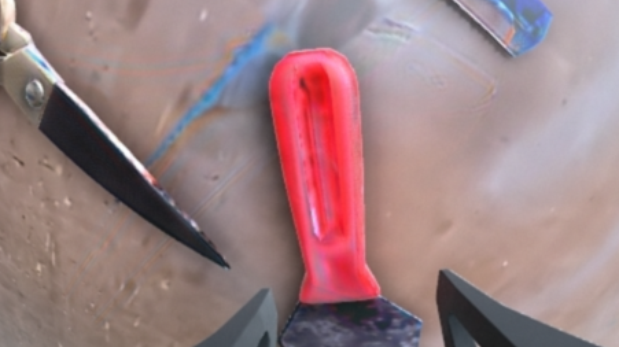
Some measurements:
**Question:** Would you say the scissors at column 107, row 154 is left or right of the gripper? Tell me briefly.
**Answer:** Left, I think.

**Question:** Is the red handled scraper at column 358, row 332 still farther away than 0.015 meters along the line the tool tip is pointing? Yes or no?
**Answer:** yes

**Question:** Lateral offset, tool tip to the point at column 180, row 158? A rough figure will do. Tell me briefly.
**Answer:** Probably 0.07 meters left.

**Question:** Measured only along the gripper's pointing direction, how far away from the fingertips is the point at column 180, row 158? A rough figure will do. Tell me briefly.
**Answer:** Still 0.04 meters.

**Question:** Would the jaws have to travel up or down in the wrist-cam image to be aimed directly at the scissors? Tell me briefly.
**Answer:** Up.

**Question:** how much further does the gripper need to advance to be level with the point at column 144, row 327
A rough figure will do. Tell me briefly.
**Answer:** About 0.04 meters along the axis.

